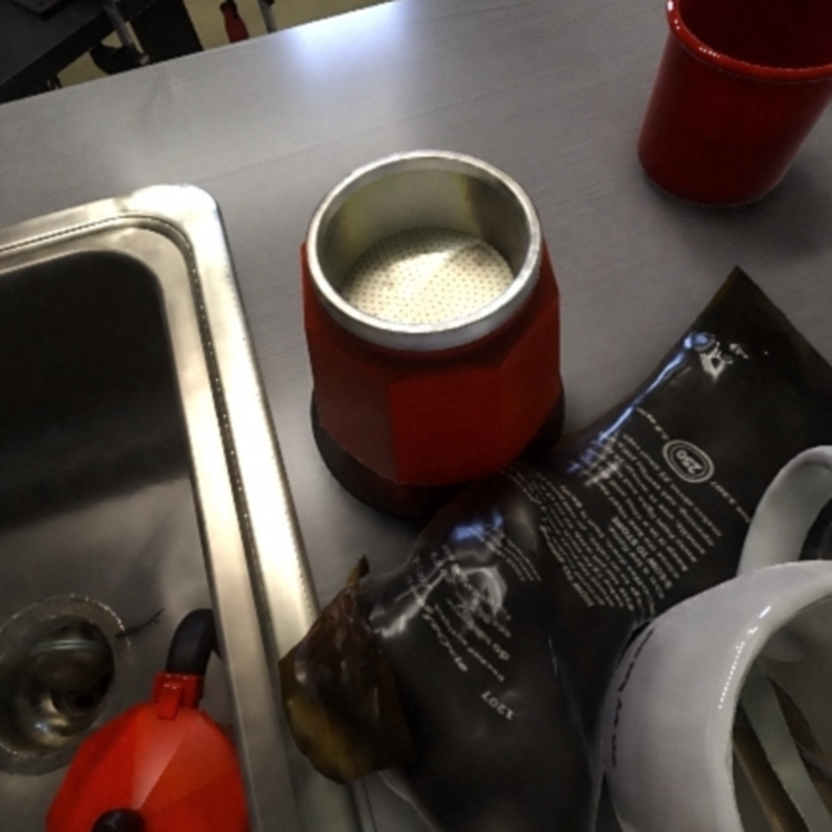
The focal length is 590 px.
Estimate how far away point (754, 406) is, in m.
0.243
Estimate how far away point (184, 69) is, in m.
0.395
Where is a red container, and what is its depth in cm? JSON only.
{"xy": [377, 421], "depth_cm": 19.4}
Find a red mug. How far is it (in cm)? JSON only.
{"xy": [733, 85], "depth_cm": 25.8}
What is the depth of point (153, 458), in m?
0.469
